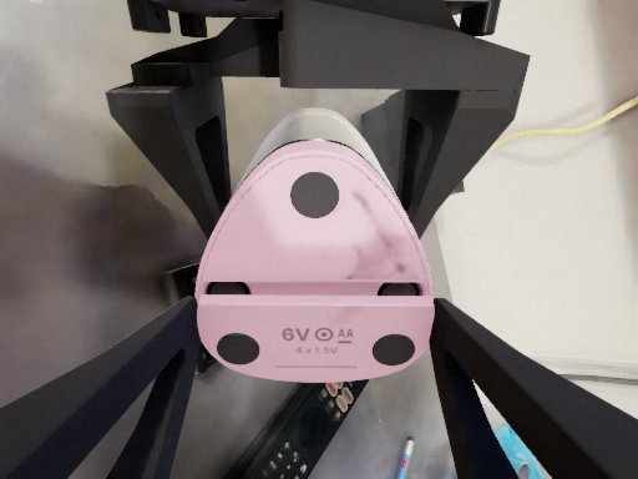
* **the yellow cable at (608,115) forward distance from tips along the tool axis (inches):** 10
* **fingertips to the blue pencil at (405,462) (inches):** 13
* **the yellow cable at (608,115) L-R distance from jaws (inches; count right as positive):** 11
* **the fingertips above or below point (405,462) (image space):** above
